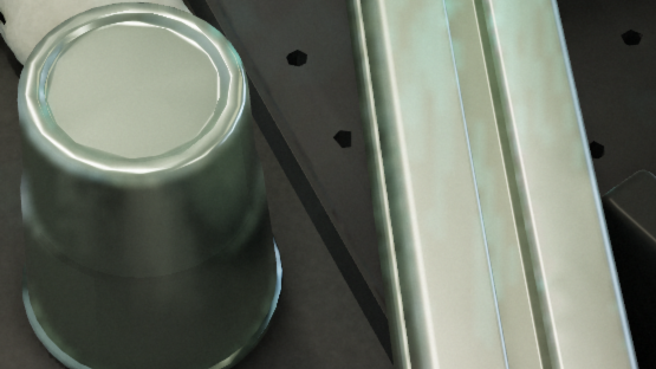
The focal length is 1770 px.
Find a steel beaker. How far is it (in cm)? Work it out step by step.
Pixel: (201, 283)
Opposite edges: (21, 199), (265, 194)
Size in pixels = √((265 - 21)² + (199 - 194)²) = 244 px
True size ≈ 4.8 cm
Depth = focal length · true size / size in pixels = 1770 · 4.8 / 244 = 34.8 cm
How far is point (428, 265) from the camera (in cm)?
33.1
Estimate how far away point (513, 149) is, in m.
0.350
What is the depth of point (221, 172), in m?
0.330
